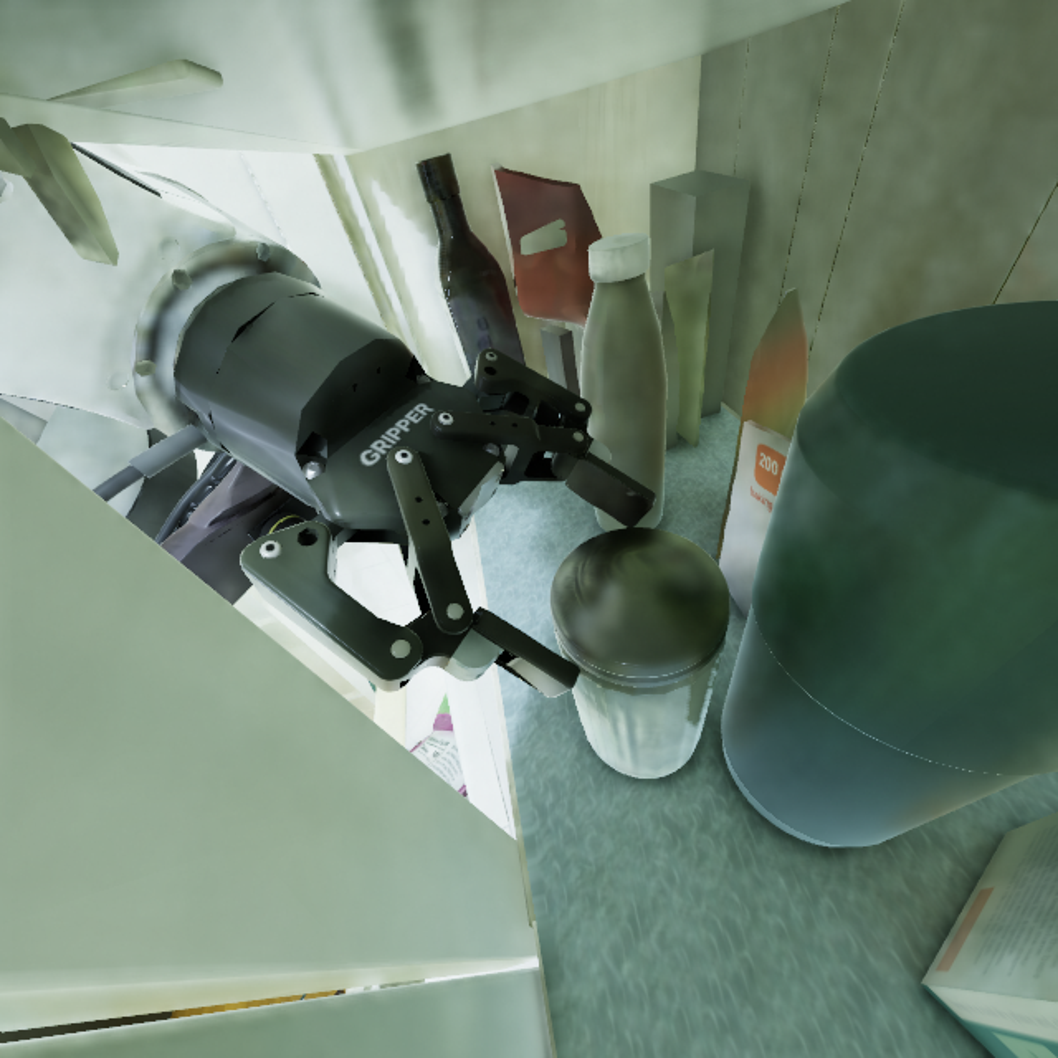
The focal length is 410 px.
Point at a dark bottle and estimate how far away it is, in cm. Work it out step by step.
Position in the image: (467, 266)
Edges: (435, 274), (493, 257)
Apparent size = √((493 − 435)² + (274 − 257)²) = 60 px
Physical size ≈ 5.5 cm
Depth = focal length × physical size ÷ apparent size = 410 × 5.5 ÷ 60 = 37.6 cm
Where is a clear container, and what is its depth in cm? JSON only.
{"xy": [676, 714], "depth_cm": 16.5}
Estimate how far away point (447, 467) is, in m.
0.154
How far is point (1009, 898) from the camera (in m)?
0.151
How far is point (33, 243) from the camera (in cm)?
9.7
